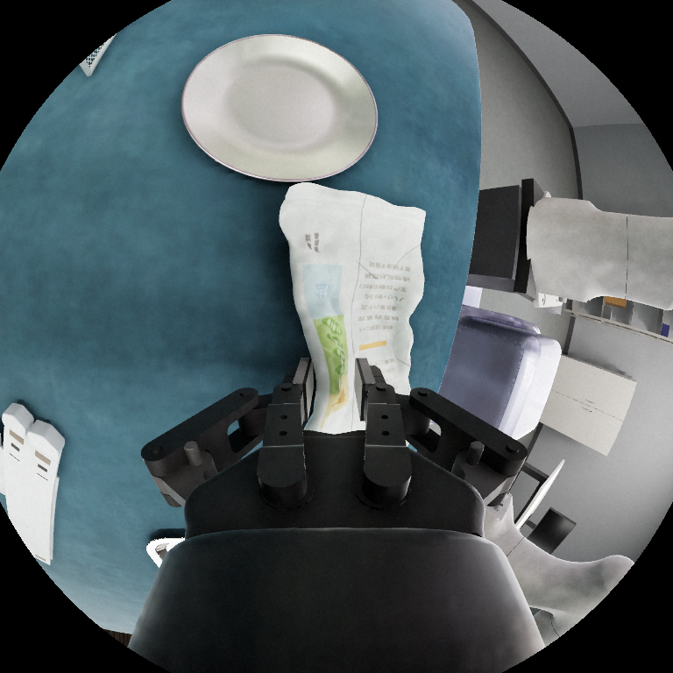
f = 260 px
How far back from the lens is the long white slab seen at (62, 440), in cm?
10.2 cm

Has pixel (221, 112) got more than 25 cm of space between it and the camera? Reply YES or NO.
NO

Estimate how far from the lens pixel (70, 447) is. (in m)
0.109 m

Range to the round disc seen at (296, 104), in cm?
12.6 cm

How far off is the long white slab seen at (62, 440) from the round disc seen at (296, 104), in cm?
29.6 cm

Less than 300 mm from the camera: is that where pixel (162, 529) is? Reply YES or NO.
YES

